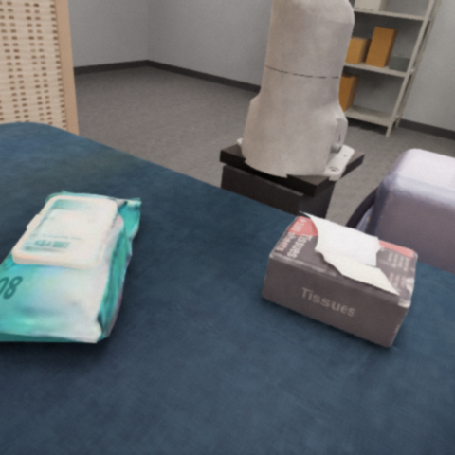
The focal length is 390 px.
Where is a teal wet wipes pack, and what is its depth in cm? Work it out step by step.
Location: (56, 260)
Edge pixels: (7, 255), (123, 283)
Size in pixels = √((123 − 7)² + (283 − 255)²) = 119 px
True size ≈ 9.1 cm
Distance = focal length × true size ÷ size in pixels = 390 × 9.1 ÷ 119 = 29.8 cm
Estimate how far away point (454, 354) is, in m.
0.327
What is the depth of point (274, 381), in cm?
28.4
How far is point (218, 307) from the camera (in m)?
0.343
